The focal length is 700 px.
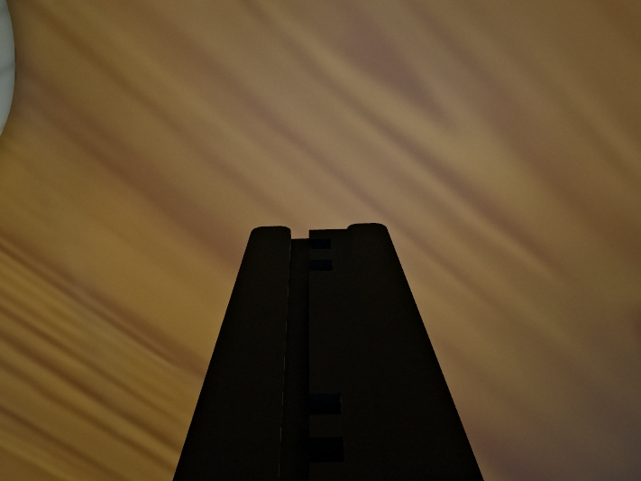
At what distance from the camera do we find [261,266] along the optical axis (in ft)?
0.197

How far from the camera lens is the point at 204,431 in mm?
42

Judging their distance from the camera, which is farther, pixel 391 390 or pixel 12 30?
pixel 12 30

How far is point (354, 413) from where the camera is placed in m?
0.043

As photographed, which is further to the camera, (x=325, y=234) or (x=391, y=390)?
(x=325, y=234)

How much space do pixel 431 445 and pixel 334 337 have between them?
1.2cm

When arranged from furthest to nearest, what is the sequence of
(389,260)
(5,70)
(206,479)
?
(5,70) → (389,260) → (206,479)

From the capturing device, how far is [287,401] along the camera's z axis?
45 millimetres

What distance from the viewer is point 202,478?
0.038 m

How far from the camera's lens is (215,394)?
0.147 feet

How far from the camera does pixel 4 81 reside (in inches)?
7.21

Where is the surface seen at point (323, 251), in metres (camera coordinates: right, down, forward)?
(0.000, 0.001, 0.062)

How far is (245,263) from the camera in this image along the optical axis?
0.061 m

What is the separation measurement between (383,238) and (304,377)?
21mm

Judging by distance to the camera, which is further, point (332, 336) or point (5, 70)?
point (5, 70)

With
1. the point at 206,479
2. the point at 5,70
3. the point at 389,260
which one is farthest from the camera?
the point at 5,70

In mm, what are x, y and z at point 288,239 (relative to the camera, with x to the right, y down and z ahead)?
(-3, 0, 65)

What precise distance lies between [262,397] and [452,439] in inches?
0.47

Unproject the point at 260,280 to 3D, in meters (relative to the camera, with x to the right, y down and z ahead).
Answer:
(-0.005, 0.003, 0.058)

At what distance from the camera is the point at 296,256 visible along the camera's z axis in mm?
63
